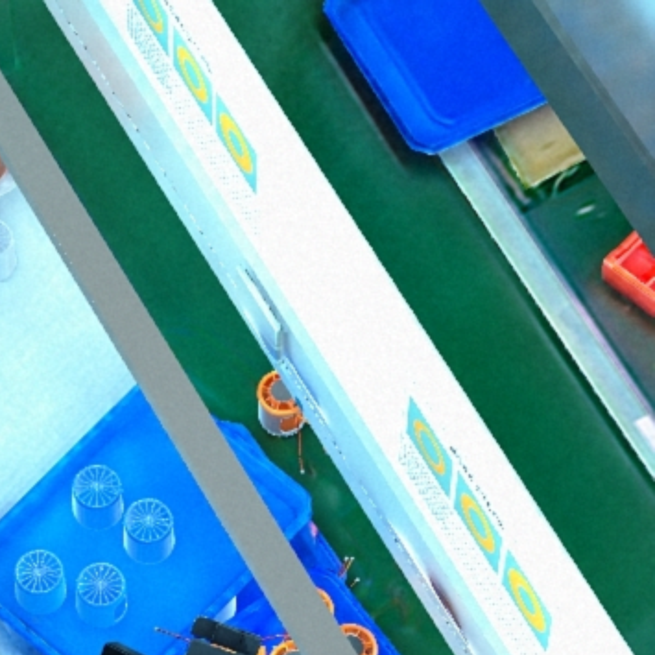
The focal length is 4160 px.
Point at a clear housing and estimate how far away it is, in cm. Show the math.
Position in the image: (91, 476)
Endpoints: (97, 464), (97, 530)
Size in the image = 530 − 464 = 66 px
True size ≈ 7.3 cm
Distance from the camera = focal length × true size / size in the image = 4160 × 7.3 / 66 = 460.1 cm
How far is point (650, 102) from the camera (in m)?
4.171
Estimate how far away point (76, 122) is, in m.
4.904
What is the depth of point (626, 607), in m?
4.601
